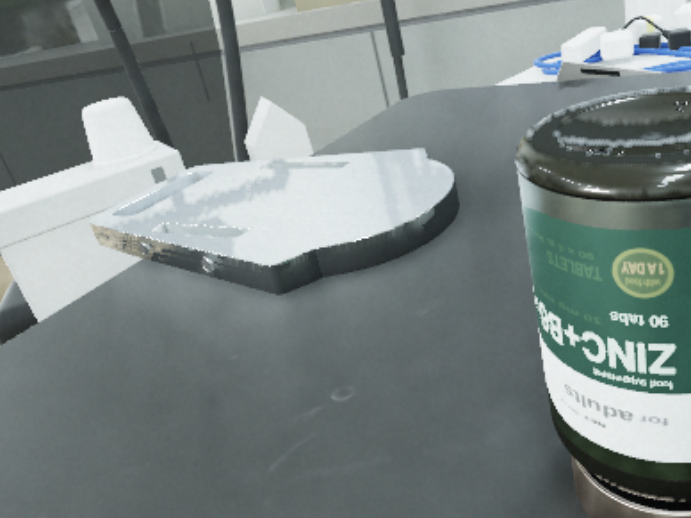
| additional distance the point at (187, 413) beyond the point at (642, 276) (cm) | 16.2 |
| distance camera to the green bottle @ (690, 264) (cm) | 11.6 |
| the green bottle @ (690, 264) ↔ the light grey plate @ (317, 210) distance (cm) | 30.4 |
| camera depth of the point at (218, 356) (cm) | 31.8 |
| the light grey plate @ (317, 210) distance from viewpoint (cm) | 40.7 |
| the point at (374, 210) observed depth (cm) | 38.3 |
